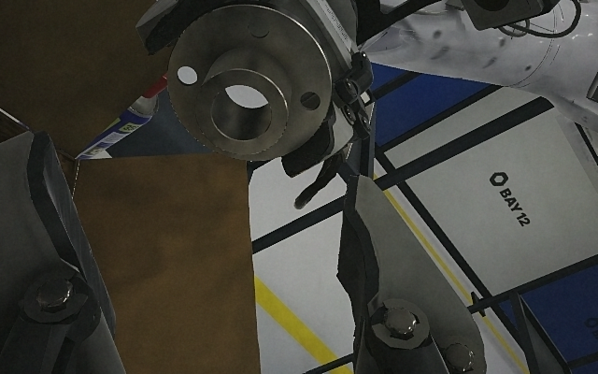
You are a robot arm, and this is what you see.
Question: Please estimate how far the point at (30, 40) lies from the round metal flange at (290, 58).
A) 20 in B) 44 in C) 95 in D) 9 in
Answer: D)

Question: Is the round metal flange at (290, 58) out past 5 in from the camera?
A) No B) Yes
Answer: B)

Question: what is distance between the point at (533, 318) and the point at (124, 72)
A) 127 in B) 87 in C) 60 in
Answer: C)

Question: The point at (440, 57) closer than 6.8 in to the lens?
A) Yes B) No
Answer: B)

